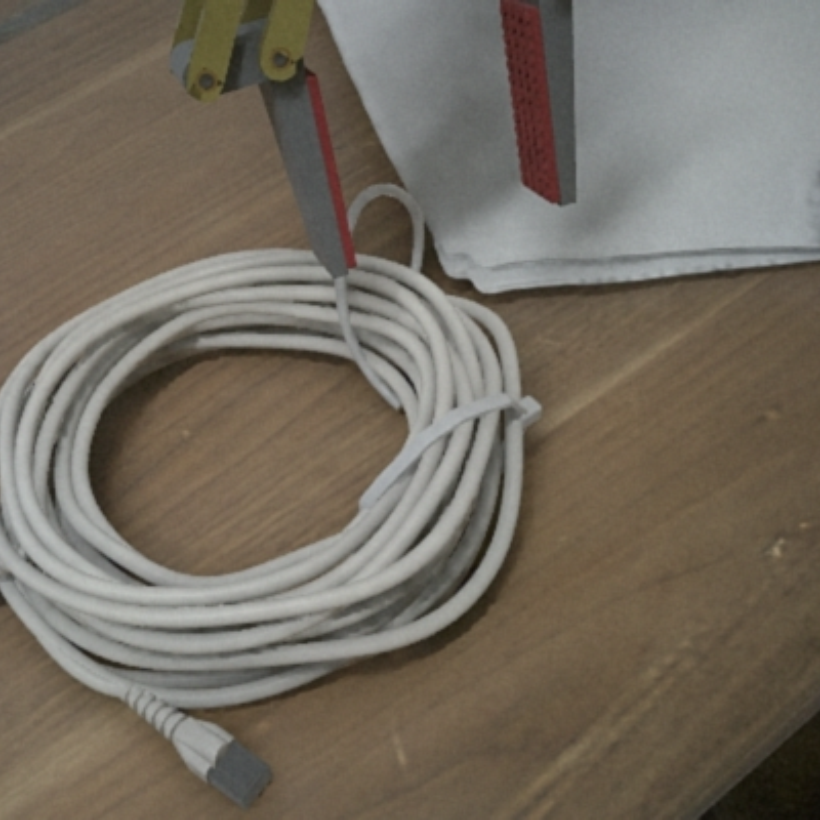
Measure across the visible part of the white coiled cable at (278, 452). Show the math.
Physical size ≈ 16.4 cm
Edges: (52, 657), (453, 295)
Size in pixels = √((453 − 52)² + (657 − 295)²) = 540 px
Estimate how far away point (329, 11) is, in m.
0.506
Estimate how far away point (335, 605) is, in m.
0.292
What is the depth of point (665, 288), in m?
0.398
